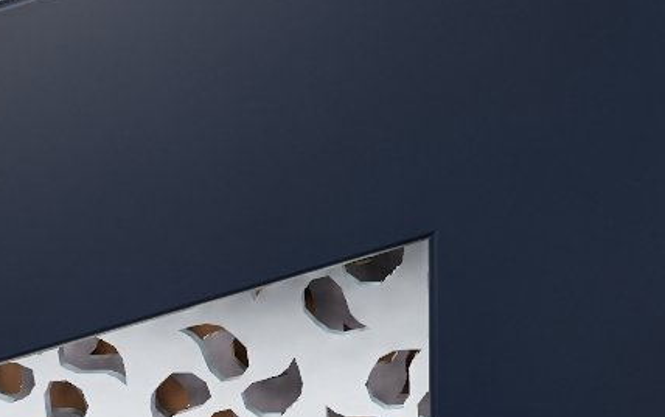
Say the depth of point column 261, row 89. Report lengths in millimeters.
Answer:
Around 105 millimeters.
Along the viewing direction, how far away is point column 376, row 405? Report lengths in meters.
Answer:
Close to 0.166 meters.
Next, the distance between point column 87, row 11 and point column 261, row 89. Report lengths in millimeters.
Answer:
It comes to 16 millimeters.
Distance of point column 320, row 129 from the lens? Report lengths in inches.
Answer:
It's roughly 4.2 inches from the lens.
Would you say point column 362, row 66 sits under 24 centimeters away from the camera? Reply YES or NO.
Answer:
YES
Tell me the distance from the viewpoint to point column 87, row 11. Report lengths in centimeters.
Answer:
It's 10.5 centimeters away.
